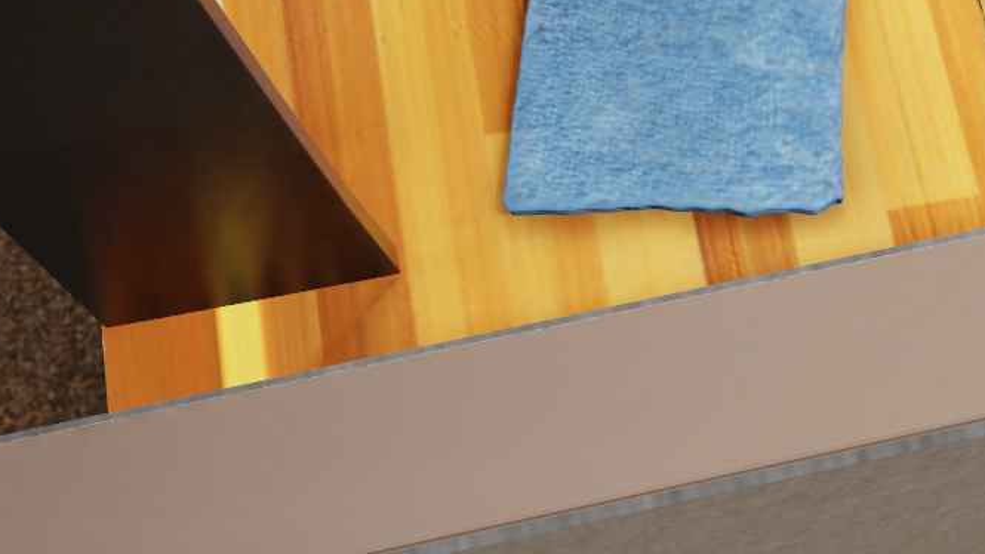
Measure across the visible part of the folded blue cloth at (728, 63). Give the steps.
True size ≈ 10.3 cm
Edge pixels: (520, 58), (843, 67)
Size in pixels = sqrt((843 - 520)^2 + (67 - 58)^2) = 323 px
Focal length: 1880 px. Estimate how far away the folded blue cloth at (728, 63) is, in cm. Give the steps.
Distance = focal length * true size / size in pixels = 1880 * 10.3 / 323 = 60.0 cm
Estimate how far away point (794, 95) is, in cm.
59.5
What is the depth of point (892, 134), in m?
0.596
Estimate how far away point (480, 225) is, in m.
0.586
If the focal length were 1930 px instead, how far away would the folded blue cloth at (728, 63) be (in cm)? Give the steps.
Distance = focal length * true size / size in pixels = 1930 * 10.3 / 323 = 61.5 cm
